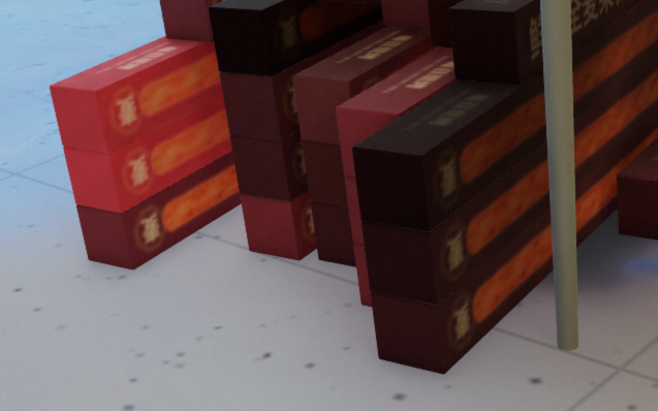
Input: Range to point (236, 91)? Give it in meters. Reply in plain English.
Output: The depth is 1.096 m.
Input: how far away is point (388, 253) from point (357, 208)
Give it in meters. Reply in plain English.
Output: Around 0.101 m.
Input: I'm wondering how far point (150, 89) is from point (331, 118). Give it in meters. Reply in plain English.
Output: Straight line: 0.191 m.
